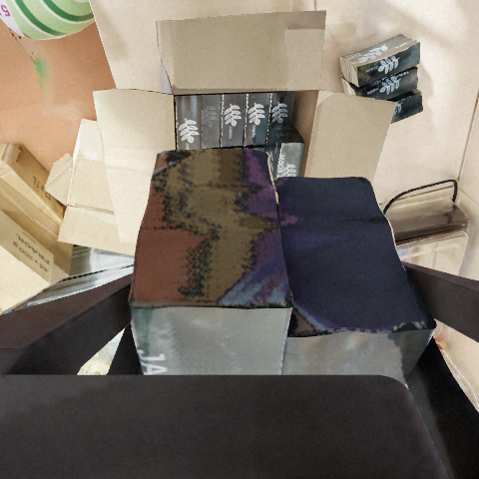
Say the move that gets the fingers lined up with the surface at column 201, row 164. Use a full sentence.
Depth aside, aligning with the surface at column 201, row 164 needs a move of 0.021 metres to the left and 0.033 metres up.
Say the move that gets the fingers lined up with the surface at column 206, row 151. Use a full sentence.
Depth aside, aligning with the surface at column 206, row 151 needs a move of 0.020 metres to the left and 0.035 metres up.
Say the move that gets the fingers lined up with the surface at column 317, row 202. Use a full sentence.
Depth aside, aligning with the surface at column 317, row 202 needs a move of 0.015 metres to the right and 0.021 metres up.
